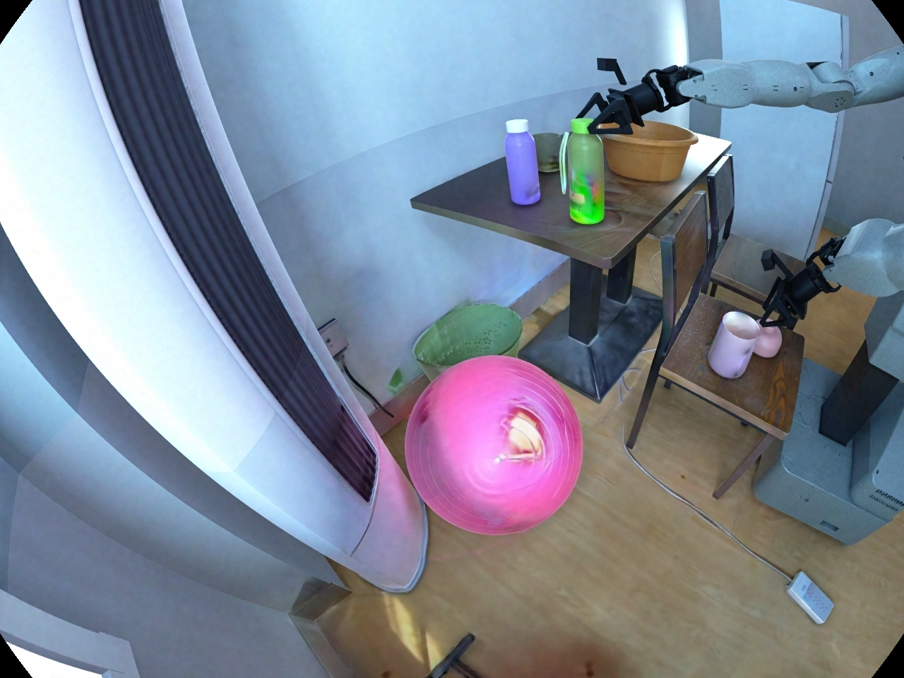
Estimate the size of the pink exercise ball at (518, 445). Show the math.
Actual size ~ 43.4 cm
Opposite edges: (404, 445), (582, 445)
Size in the image = 582 - 404 = 178 px
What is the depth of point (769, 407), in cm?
63.5
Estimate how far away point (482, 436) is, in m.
0.767
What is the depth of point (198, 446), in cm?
35.1
